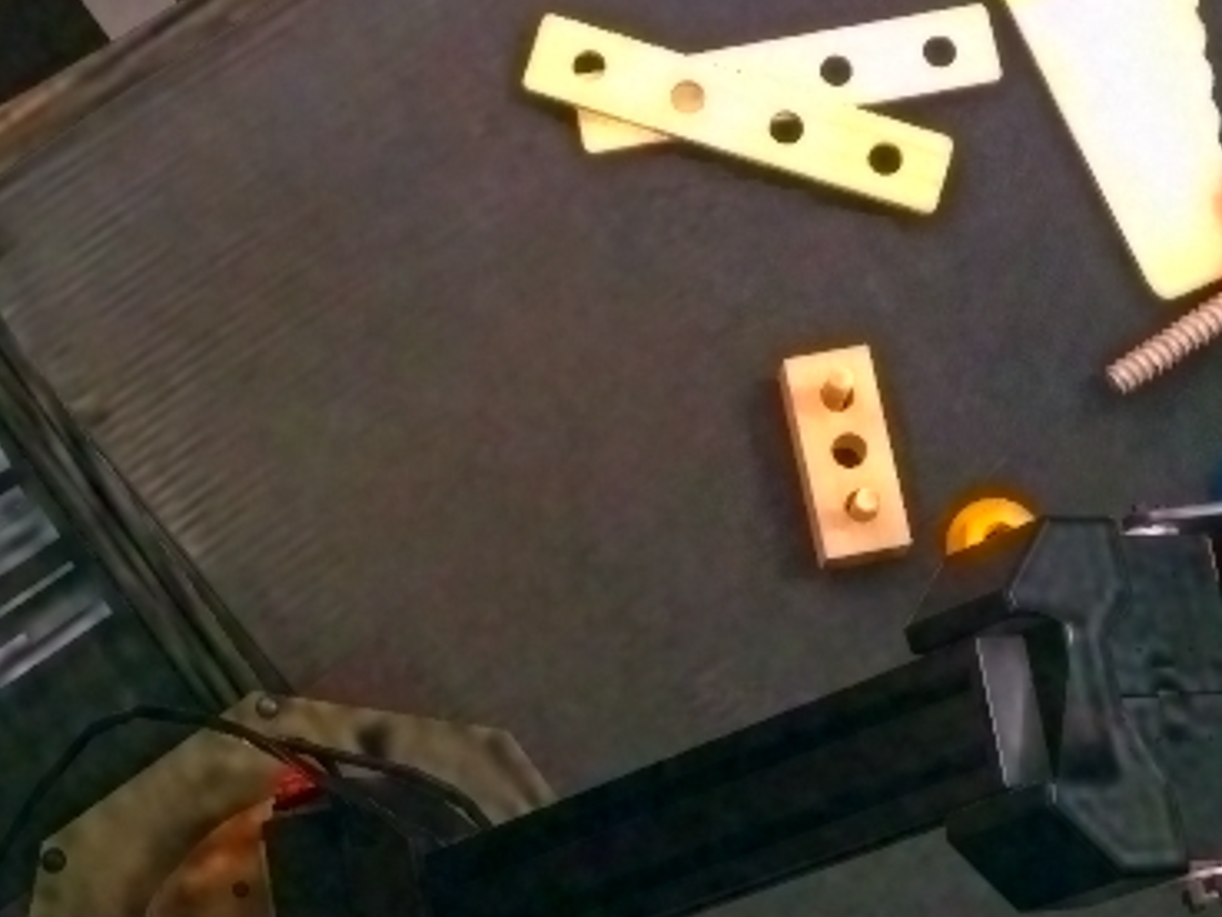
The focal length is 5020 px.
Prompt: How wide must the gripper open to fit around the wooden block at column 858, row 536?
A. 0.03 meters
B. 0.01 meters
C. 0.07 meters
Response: A

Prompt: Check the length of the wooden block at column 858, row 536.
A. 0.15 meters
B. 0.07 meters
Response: B

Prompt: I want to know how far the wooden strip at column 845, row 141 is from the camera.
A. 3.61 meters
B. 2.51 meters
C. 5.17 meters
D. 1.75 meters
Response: D

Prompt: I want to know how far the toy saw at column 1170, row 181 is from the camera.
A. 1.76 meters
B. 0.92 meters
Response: A

